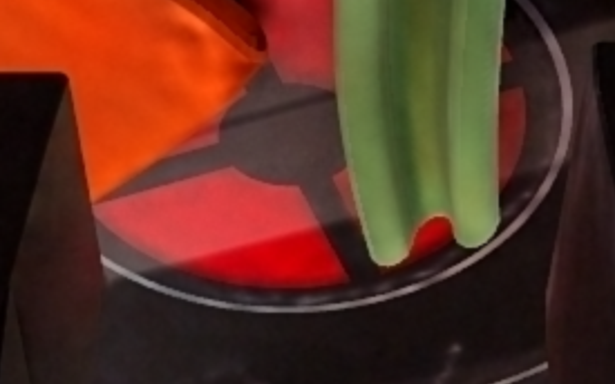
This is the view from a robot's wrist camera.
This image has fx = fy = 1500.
depth of the point at (262, 333) relative to the point at (23, 338), how much more -> About 112 mm
depth of the point at (468, 240) relative to the point at (39, 195), how much more -> About 79 mm
Distance, the point at (481, 161) to the point at (148, 14)? -> About 36 mm
Need depth of the point at (148, 14) from the camera. -> About 142 mm
Along the viewing direction, how far away is the point at (481, 161)? -> About 149 mm
What's the distance to the point at (65, 25) from the camera position? -> About 143 mm
The point at (23, 338) is how far from the point at (468, 240)? -> About 87 mm
Find the real distance, not the image one, between the point at (39, 195) and the point at (65, 25). -> About 66 mm
